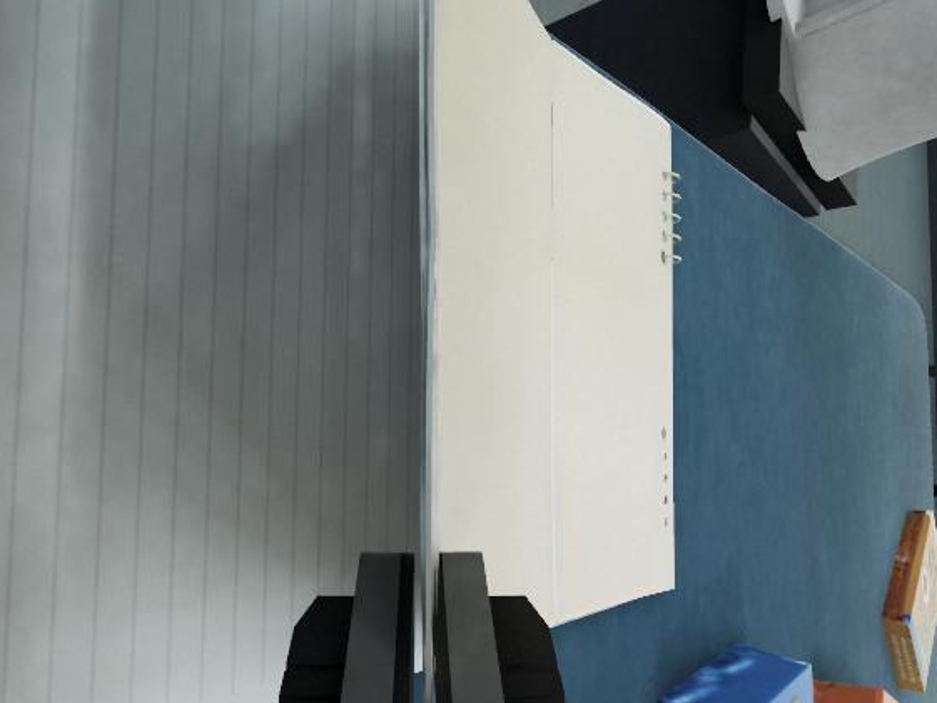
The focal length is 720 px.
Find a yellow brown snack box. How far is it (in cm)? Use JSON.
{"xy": [911, 580], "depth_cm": 63.2}
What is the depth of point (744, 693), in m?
0.323
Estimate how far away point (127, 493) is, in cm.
14.8
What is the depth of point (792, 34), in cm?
42.5
